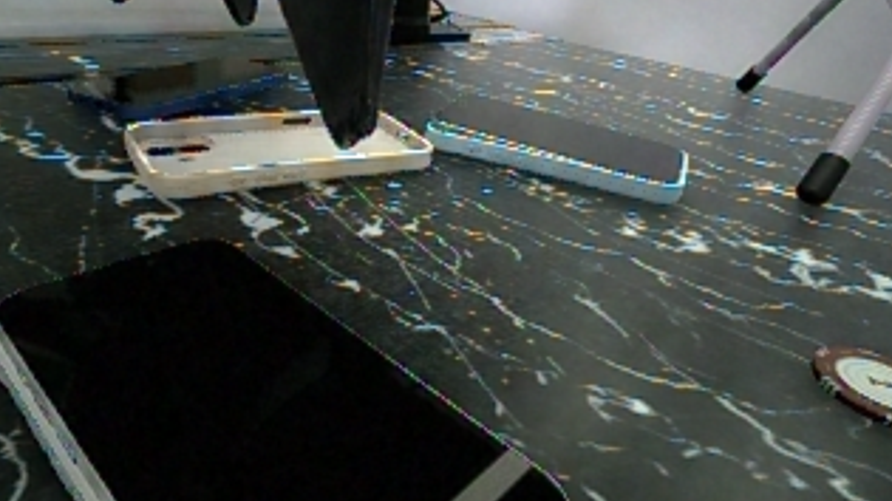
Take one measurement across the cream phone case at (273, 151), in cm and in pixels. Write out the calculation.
Real size ≈ 15.8 cm
Endpoints: (133, 161), (430, 141)
Size in the image = √((430 - 133)² + (161 - 141)²) = 298 px
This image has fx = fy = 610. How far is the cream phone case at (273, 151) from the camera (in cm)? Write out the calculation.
Distance = focal length × real size / size in the image = 610 × 15.8 / 298 = 32.3 cm
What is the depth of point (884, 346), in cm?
22.5
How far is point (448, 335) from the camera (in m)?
0.203
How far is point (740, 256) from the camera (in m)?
0.282
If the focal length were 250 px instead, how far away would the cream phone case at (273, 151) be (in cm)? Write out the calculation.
Distance = focal length × real size / size in the image = 250 × 15.8 / 298 = 13.3 cm
